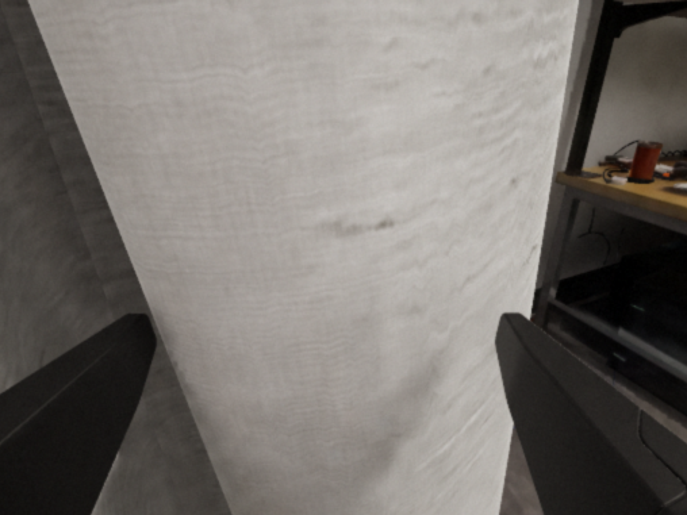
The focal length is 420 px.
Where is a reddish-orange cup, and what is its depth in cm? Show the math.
Pixel: (651, 157)
Endpoints: (641, 178), (650, 142)
Size in pixels = √((650 − 641)² + (178 − 142)²) = 37 px
True size ≈ 13.4 cm
Distance = focal length × true size / size in pixels = 420 × 13.4 / 37 = 152.1 cm
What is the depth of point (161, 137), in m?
0.069
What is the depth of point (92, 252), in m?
0.161
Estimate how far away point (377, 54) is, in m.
0.068
